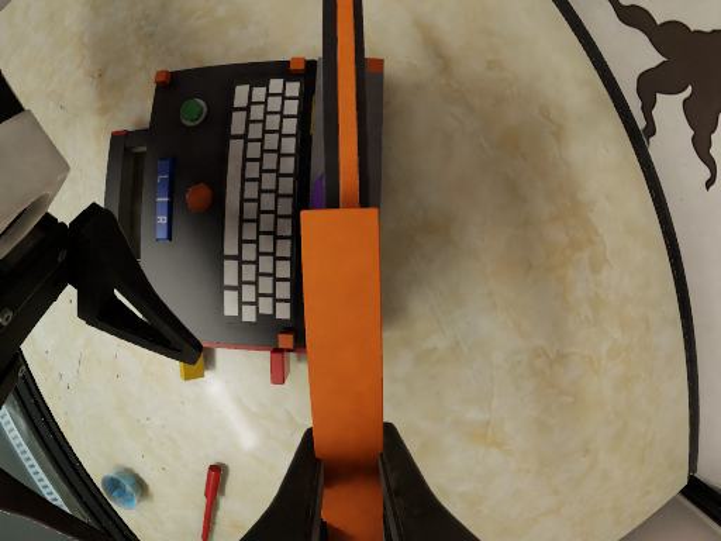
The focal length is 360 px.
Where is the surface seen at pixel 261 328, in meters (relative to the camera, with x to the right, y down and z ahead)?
(-0.070, 0.041, 0.248)

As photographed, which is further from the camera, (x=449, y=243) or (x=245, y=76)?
(x=449, y=243)

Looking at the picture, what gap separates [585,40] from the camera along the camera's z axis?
297mm

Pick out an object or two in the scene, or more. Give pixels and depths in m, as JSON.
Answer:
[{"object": "small blue container", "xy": [123, 490], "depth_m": 0.298}, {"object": "trackball", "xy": [196, 197], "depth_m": 0.234}, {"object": "lid", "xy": [355, 157], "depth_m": 0.090}, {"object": "rocker switch", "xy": [165, 171], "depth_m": 0.232}, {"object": "red rectangular panel", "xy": [278, 362], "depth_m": 0.246}, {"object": "bar", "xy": [335, 319], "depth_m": 0.074}]

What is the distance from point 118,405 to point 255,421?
149mm

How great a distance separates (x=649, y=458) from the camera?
1.031 ft

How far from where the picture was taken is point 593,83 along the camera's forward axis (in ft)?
0.915

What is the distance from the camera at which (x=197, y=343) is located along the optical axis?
0.156 m

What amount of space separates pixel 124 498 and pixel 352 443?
40.5 centimetres

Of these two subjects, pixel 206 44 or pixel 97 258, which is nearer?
pixel 97 258

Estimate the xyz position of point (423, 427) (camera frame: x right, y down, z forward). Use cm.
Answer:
(5.5, 13.9, 29.9)

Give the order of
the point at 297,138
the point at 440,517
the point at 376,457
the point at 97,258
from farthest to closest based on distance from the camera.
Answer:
the point at 297,138
the point at 97,258
the point at 376,457
the point at 440,517

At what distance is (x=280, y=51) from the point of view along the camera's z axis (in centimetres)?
27.1

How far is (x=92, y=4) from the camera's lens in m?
0.257

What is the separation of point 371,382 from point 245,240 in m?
0.185

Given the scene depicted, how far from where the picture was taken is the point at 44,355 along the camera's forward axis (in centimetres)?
28.5

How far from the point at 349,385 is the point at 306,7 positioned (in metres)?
0.329

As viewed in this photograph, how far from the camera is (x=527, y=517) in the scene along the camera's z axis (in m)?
0.312
